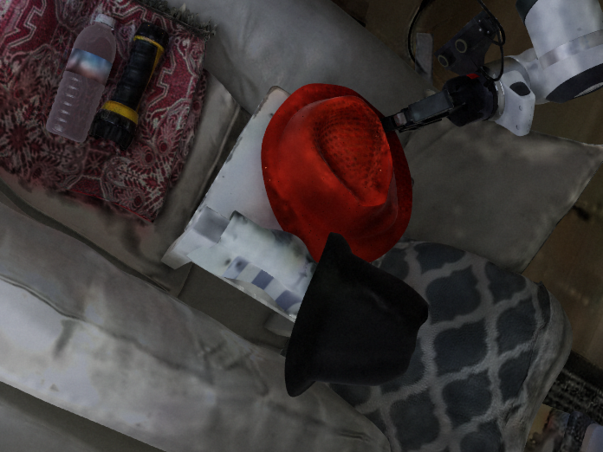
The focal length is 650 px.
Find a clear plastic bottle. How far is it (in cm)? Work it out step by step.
Position in the image: (95, 55)
Edges: (64, 136), (103, 23)
Size in pixels = √((103 − 64)² + (136 − 23)²) = 120 px
True size ≈ 18.4 cm
Depth = focal length × true size ÷ size in pixels = 650 × 18.4 ÷ 120 = 99.7 cm
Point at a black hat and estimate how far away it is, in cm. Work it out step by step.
Position in the image: (366, 317)
Edges: (299, 309), (413, 353)
Size in pixels = √((413 − 299)² + (353 − 309)²) = 122 px
True size ≈ 13.6 cm
Depth = focal length × true size ÷ size in pixels = 650 × 13.6 ÷ 122 = 72.5 cm
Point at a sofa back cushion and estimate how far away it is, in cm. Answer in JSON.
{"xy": [63, 330], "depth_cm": 78.4}
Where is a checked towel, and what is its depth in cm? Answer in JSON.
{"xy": [248, 247], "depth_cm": 68.0}
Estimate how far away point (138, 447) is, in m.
0.928
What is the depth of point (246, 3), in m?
1.159
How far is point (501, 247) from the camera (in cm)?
113.1
